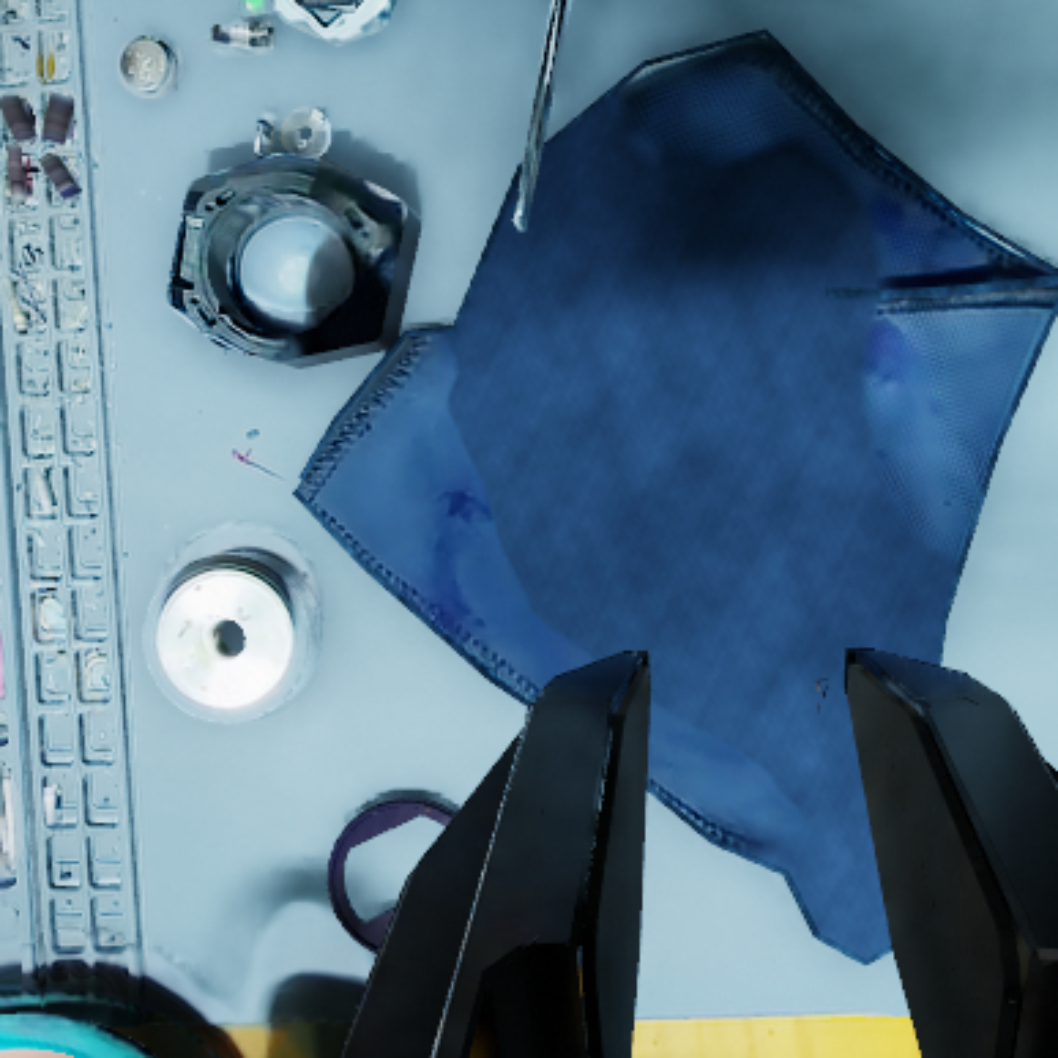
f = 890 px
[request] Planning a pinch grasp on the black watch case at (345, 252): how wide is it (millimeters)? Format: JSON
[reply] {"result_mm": 47}
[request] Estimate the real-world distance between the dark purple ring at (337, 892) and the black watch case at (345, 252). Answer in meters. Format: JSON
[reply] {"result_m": 0.135}
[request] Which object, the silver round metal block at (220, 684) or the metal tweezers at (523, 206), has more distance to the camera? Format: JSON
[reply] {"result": "silver round metal block"}
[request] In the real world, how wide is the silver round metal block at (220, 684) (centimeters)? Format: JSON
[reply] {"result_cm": 3.5}
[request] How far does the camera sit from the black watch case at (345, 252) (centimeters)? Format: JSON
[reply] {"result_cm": 18.6}
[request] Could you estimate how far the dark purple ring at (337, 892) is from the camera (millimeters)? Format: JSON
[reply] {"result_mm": 189}
